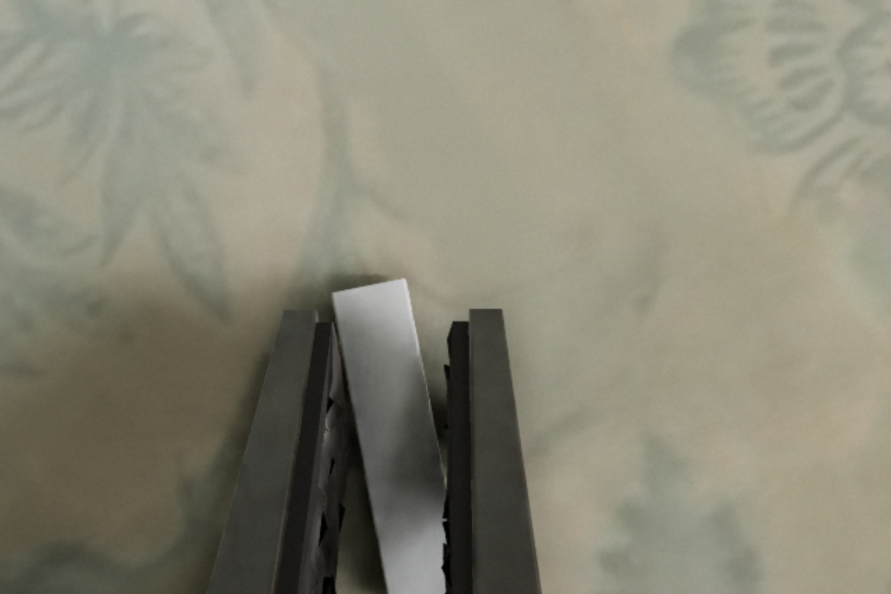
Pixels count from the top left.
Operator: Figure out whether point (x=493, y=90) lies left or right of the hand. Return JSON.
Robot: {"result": "right"}
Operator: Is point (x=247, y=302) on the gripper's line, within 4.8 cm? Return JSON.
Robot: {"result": true}
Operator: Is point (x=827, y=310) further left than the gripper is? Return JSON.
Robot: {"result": false}
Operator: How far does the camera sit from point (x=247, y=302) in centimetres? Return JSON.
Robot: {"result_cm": 13.3}
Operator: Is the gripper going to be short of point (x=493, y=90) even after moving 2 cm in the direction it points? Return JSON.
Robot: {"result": true}
